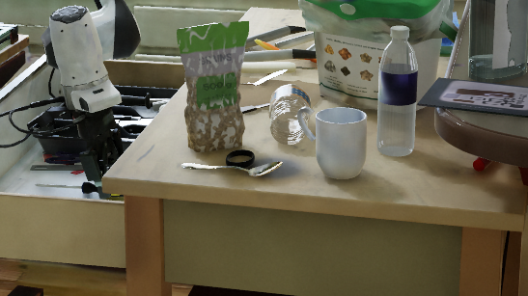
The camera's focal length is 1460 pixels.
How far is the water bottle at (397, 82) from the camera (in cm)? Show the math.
Physical size ≈ 21.6 cm
Opposite edges: (395, 156), (399, 26)
Apparent size = sqrt((399 - 395)^2 + (156 - 26)^2) = 130 px
Distance from the camera = focal length * physical size / apparent size = 1460 * 21.6 / 130 = 242.6 cm
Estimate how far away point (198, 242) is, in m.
2.386
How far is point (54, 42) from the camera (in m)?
2.657
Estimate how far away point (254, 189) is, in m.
2.277
